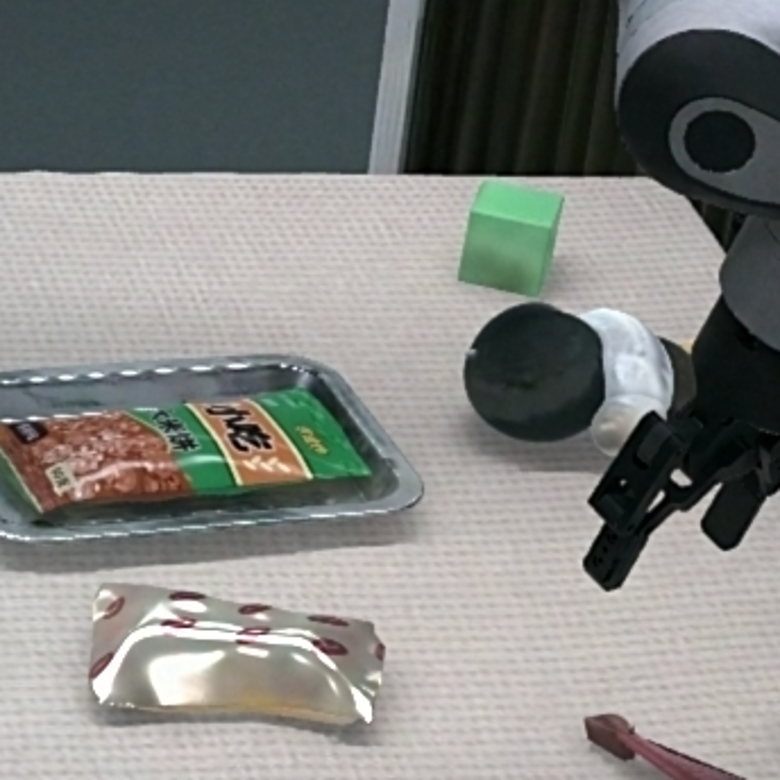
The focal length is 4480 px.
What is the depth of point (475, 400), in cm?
261.8
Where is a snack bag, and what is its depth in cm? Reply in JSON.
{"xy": [261, 434], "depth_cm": 254.2}
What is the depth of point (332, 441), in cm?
257.3
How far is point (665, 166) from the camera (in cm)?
201.3
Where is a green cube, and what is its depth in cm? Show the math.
Pixel: (506, 241)
Endpoints: (499, 289), (521, 186)
Apparent size = sqrt((521 - 499)**2 + (289 - 186)**2) = 105 px
Actual size ~ 7.0 cm
Distance = focal length * actual size / apparent size = 4480 * 7.0 / 105 = 298.7 cm
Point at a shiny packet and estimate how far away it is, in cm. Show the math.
Pixel: (184, 647)
Endpoints: (93, 640), (380, 678)
Apparent size = sqrt((380 - 93)**2 + (678 - 640)**2) = 290 px
Actual size ~ 15.1 cm
Distance = focal length * actual size / apparent size = 4480 * 15.1 / 290 = 233.3 cm
